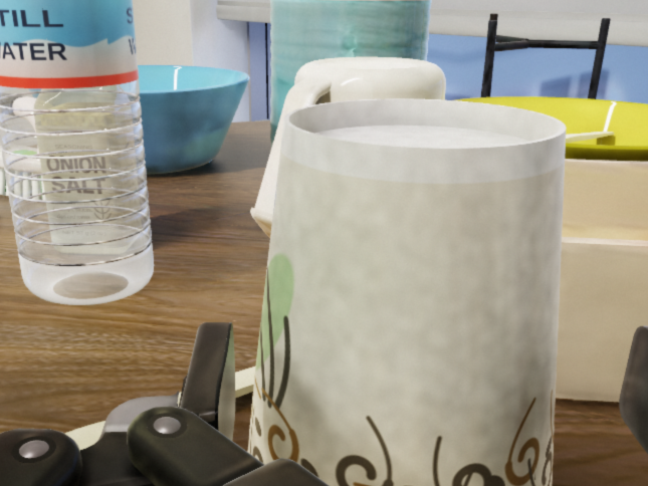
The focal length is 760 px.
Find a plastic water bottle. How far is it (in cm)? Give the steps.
Pixel: (93, 191)
Edges: (0, 140), (142, 128)
Apparent size = sqrt((142 - 0)**2 + (140 - 128)**2) = 143 px
Real size ~ 6.1 cm
Depth = focal length * real size / apparent size = 760 * 6.1 / 143 = 32.4 cm
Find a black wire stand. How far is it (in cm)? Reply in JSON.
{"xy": [489, 55], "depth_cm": 58.3}
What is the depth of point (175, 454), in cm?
10.7
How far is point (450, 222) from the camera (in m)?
0.14
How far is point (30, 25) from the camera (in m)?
0.30
